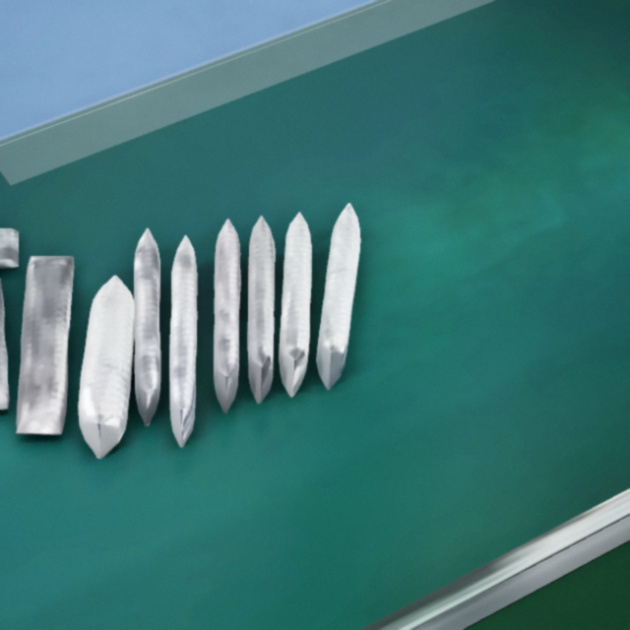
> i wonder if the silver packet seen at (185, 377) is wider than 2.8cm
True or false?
false
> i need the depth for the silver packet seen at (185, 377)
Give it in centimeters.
81.8cm
